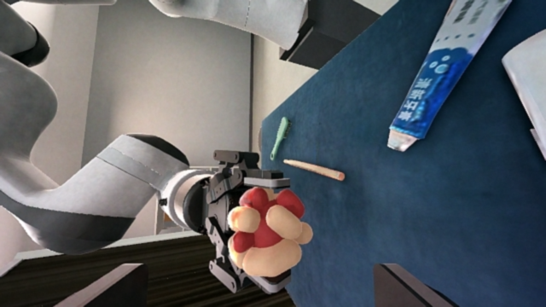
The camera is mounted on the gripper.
[request] How close are the fingertips to the wooden drumstick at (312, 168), distance-wise in inches?
[reply] 12.2
[request] How far should you strafe to line up with the surface at (463, 266) in inches? Use signs: + is right.
[reply] 7.5
[request] sideways offset the surface at (421, 112) vs gripper
(Unit: inches) Use signs: + is right.
[reply] 6.4
[request] which direction should the robot hand go, and how much, to face the surface at (107, 189) straight on
(Unit: inches) Positive means right and down.
[reply] (-8.4, -0.6)
[request] Along the tool's up/down axis, how far is the surface at (421, 112) from the gripper's pointing line in inches? Positive means down.
[reply] -4.1
[request] Along the approach direction, how far must the gripper still advance to reach the surface at (463, 266) in inches?
[reply] 3.8
[request] how much further does the gripper need to advance to be level with the surface at (107, 189)
(Unit: inches)
[reply] 5.7
